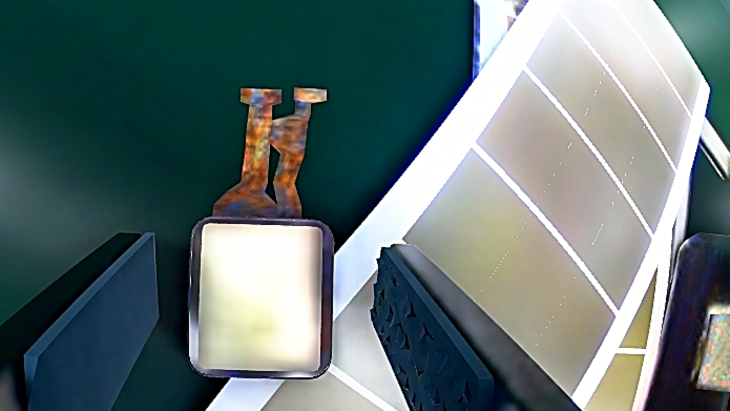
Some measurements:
* **side offset from the gripper to the small screen located at column 256, row 261:** left: 2 mm
* **fingers to the spot at pixel column 668, row 120 forward along the gripper's axis:** 47 mm
* **the spot at pixel column 668, row 120 vertical alignment error from the gripper axis, hand camera:** up: 46 mm
